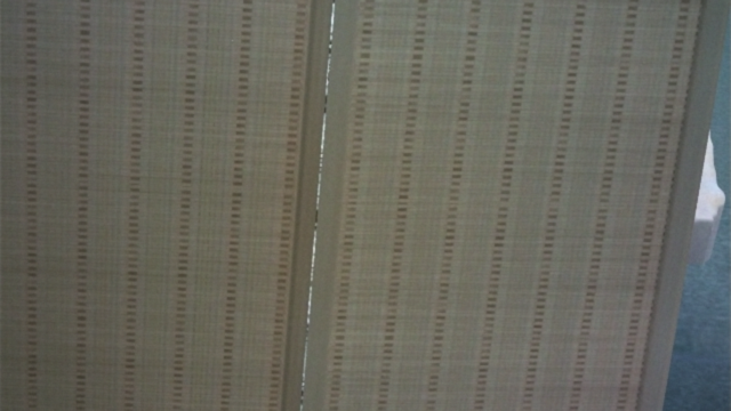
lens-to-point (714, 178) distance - 2.98 m.
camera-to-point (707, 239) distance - 2.90 m.
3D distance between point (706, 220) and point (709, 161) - 0.16 m.
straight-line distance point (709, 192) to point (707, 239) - 0.08 m.
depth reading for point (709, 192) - 2.94 m.
